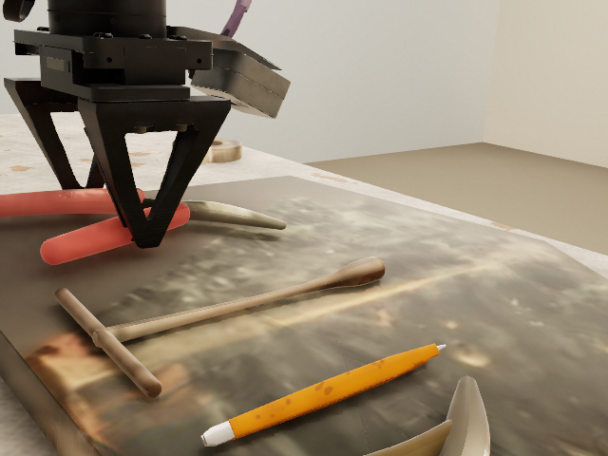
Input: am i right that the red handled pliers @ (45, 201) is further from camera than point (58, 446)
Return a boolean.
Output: True
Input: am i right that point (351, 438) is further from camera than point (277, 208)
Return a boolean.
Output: False
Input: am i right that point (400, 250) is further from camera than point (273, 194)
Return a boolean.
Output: False
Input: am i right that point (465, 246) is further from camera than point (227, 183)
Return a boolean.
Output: False
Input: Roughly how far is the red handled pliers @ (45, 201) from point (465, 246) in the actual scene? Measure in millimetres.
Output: I get 237 millimeters.
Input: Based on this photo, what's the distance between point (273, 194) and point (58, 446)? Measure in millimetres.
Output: I'd say 280 millimeters.
